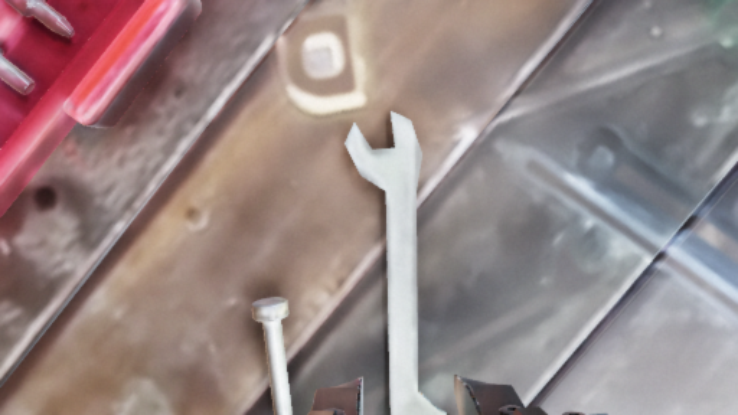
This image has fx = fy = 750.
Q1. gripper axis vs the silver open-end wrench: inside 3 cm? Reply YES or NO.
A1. NO

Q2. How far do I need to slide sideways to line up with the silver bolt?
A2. left by 4.4 cm

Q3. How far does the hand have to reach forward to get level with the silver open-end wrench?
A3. 3.9 cm

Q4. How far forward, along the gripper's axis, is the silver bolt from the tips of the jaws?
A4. 3.5 cm

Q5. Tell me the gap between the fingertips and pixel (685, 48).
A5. 15.4 cm

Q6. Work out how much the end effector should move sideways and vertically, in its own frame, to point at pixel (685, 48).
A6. right by 10.0 cm, then up by 10.9 cm

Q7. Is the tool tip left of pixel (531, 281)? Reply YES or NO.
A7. YES

